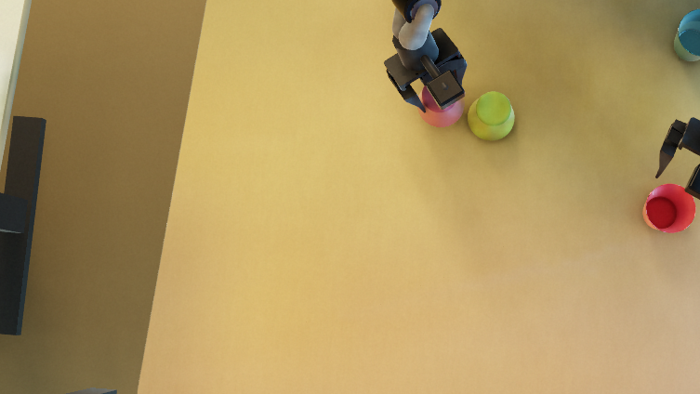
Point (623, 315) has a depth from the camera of 5.5 ft.
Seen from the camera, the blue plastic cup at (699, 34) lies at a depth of 5.5 ft.
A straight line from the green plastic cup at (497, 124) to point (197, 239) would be 1.7 ft long.
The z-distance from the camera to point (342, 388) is 5.6 ft.
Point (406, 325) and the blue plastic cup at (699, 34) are 2.2 ft apart.
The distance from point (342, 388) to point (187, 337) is 0.9 ft.
